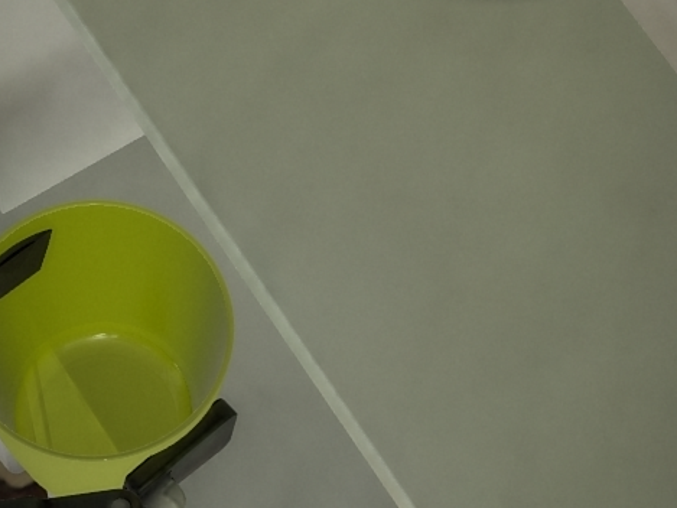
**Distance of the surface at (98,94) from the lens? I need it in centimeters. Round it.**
74cm

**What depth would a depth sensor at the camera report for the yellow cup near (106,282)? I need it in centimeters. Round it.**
72cm

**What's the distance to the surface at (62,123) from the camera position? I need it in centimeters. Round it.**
74cm

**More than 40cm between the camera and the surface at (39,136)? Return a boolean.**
true

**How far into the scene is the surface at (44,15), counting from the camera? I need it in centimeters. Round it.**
67cm

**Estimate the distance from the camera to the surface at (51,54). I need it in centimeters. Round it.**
70cm

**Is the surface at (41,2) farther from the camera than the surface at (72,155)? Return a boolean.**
false

